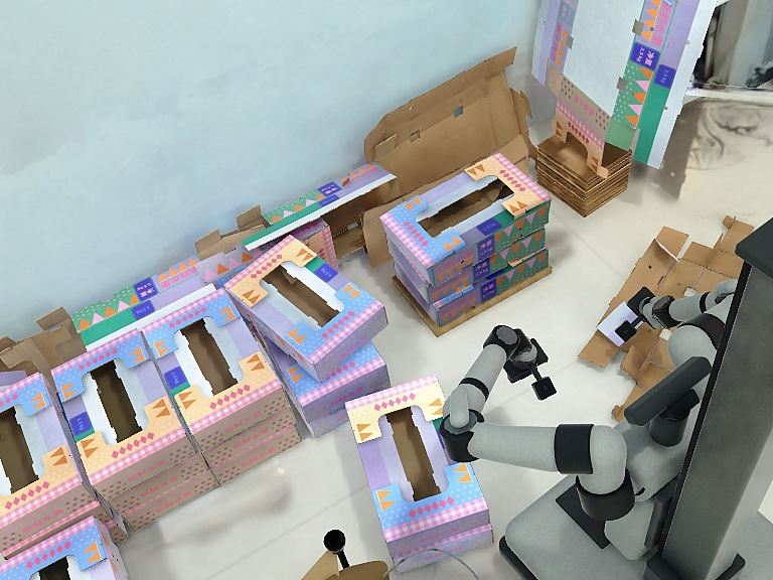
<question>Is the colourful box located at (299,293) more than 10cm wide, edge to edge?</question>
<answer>yep</answer>
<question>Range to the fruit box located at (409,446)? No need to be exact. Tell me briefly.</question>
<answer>In camera coordinates, the fruit box located at (409,446) has a depth of 219cm.</answer>
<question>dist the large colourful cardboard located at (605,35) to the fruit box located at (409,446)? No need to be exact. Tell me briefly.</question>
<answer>The large colourful cardboard located at (605,35) and the fruit box located at (409,446) are 125cm apart.</answer>
